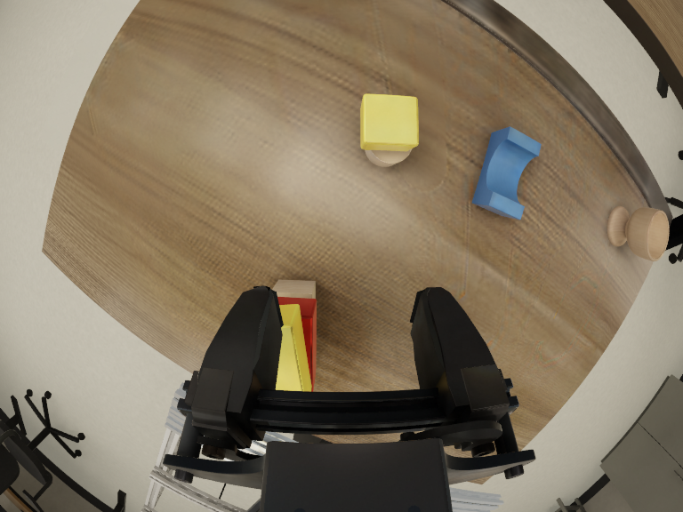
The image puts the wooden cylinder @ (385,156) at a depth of 18 cm.
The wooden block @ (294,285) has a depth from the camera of 22 cm.
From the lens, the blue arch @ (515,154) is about 19 cm away.
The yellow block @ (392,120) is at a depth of 15 cm.
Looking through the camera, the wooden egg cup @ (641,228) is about 17 cm away.
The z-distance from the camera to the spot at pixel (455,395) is 7 cm.
